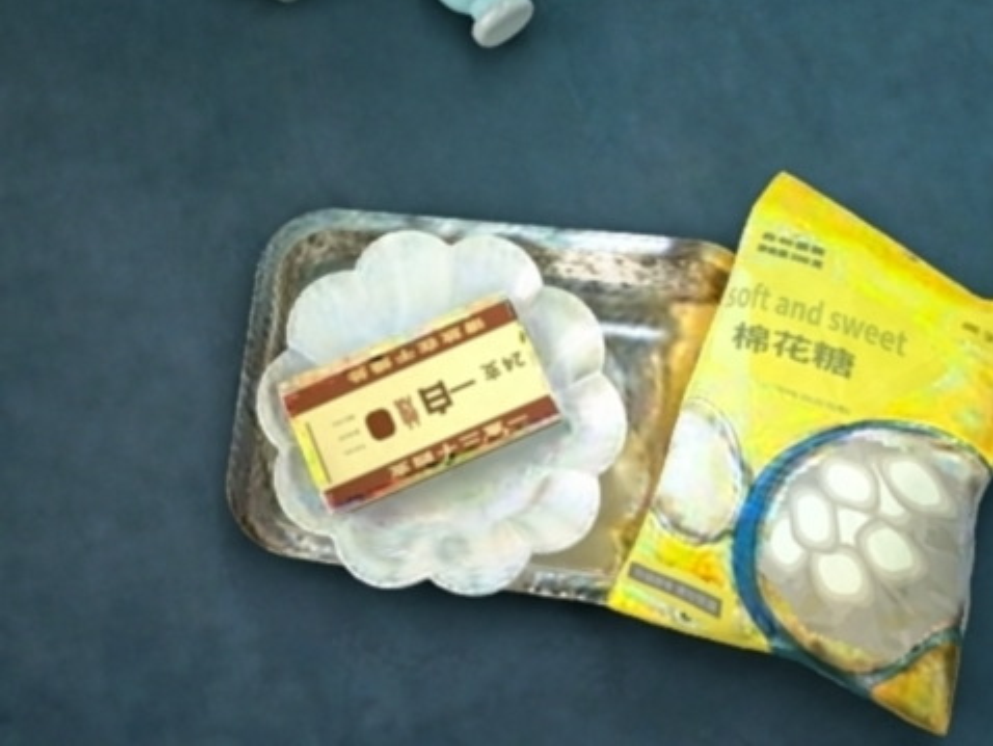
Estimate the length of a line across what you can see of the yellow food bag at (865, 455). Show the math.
True size ≈ 14.8 cm
Endpoints: (688, 389), (980, 498)
Size in the image = √((980 − 688)² + (498 − 389)²) = 312 px
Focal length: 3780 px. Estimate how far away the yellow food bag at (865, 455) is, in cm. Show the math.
Depth = focal length × true size / size in the image = 3780 × 14.8 / 312 = 179.3 cm
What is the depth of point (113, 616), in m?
1.787
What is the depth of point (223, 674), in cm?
178.0
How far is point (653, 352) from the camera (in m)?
1.847
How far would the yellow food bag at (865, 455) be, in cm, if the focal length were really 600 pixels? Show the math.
Depth = focal length × true size / size in the image = 600 × 14.8 / 312 = 28.5 cm
